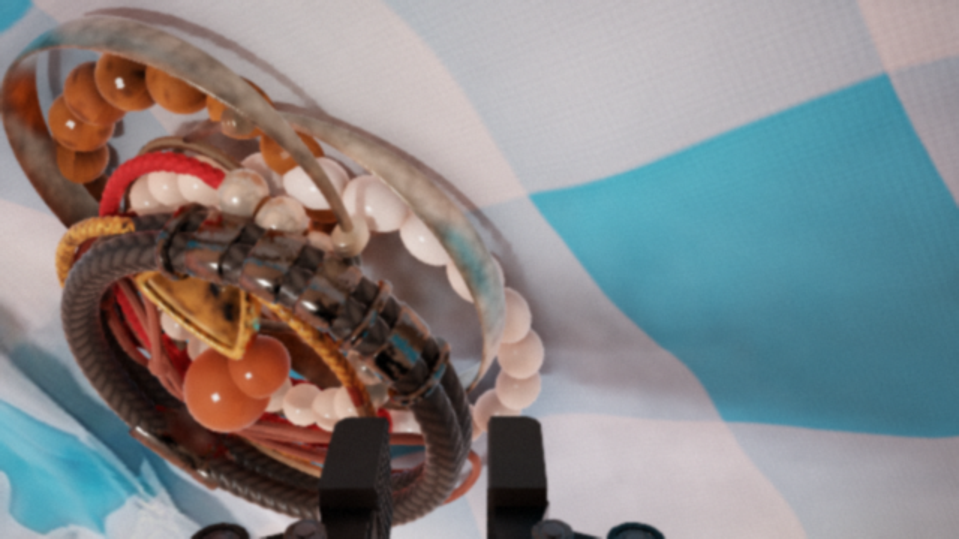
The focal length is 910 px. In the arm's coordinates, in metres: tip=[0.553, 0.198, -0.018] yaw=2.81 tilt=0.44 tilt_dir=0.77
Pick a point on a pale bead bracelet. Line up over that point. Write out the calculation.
Pale bead bracelet: pixel (159, 192)
Where the gripper would land: (452, 425)
Gap right in the image ≈ -0.050 m
Gap up in the image ≈ 0.027 m
Image right, in the arm's axes = (cos(yaw), sin(yaw)) = (cos(2.81), sin(2.81)) = (-0.946, 0.326)
Image up, in the arm's axes = (-sin(yaw), cos(yaw)) = (-0.326, -0.946)
Move = gap right * image right + gap up * image up = -0.050 * (-0.946, 0.326) + 0.027 * (-0.326, -0.946) = (0.038, -0.042) m
New position = tip + move = (0.553, 0.198) + (0.038, -0.042) = (0.591, 0.156) m
Length of the move = sqrt(0.038^2 + (-0.042)^2) = 0.057 m
Lined up before the move (within 0.02 m)? 0.057 >= 0.02, so no
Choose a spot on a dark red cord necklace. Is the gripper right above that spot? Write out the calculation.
Dark red cord necklace: pixel (249, 366)
Where the gripper would land: (452, 425)
Gap right in the image ≈ -0.035 m
Gap up in the image ≈ 0.002 m
Image right, in the arm's axes = (cos(yaw), sin(yaw)) = (cos(2.81), sin(2.81)) = (-0.946, 0.326)
Image up, in the arm's axes = (-sin(yaw), cos(yaw)) = (-0.326, -0.946)
Move = gap right * image right + gap up * image up = -0.035 * (-0.946, 0.326) + 0.002 * (-0.326, -0.946) = (0.032, -0.013) m
New position = tip + move = (0.553, 0.198) + (0.032, -0.013) = (0.585, 0.185) m
Length of the move = sqrt(0.032^2 + (-0.013)^2) = 0.035 m
Lined up (within 0.02 m)? 0.035 >= 0.02, so no
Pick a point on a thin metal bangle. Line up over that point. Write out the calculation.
Thin metal bangle: pixel (345, 241)
Where the gripper would land: (452, 425)
Gap right in the image ≈ -0.017 m
Gap up in the image ≈ 0.029 m
Image right, in the arm's axes = (cos(yaw), sin(yaw)) = (cos(2.81), sin(2.81)) = (-0.946, 0.326)
Image up, in the arm's axes = (-sin(yaw), cos(yaw)) = (-0.326, -0.946)
Move = gap right * image right + gap up * image up = -0.017 * (-0.946, 0.326) + 0.029 * (-0.326, -0.946) = (0.007, -0.033) m
New position = tip + move = (0.553, 0.198) + (0.007, -0.033) = (0.560, 0.165) m
Length of the move = sqrt(0.007^2 + (-0.033)^2) = 0.034 m
Lined up before the move (within 0.02 m)? 0.034 >= 0.02, so no
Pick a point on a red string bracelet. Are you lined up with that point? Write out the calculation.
Red string bracelet: pixel (152, 156)
Where the gripper would land: (452, 425)
Gap right in the image ≈ -0.050 m
Gap up in the image ≈ 0.034 m
Image right, in the arm's axes = (cos(yaw), sin(yaw)) = (cos(2.81), sin(2.81)) = (-0.946, 0.326)
Image up, in the arm's axes = (-sin(yaw), cos(yaw)) = (-0.326, -0.946)
Move = gap right * image right + gap up * image up = -0.050 * (-0.946, 0.326) + 0.034 * (-0.326, -0.946) = (0.036, -0.048) m
New position = tip + move = (0.553, 0.198) + (0.036, -0.048) = (0.589, 0.150) m
Length of the move = sqrt(0.036^2 + (-0.048)^2) = 0.060 m
Lined up (within 0.02 m)? 0.060 >= 0.02, so no
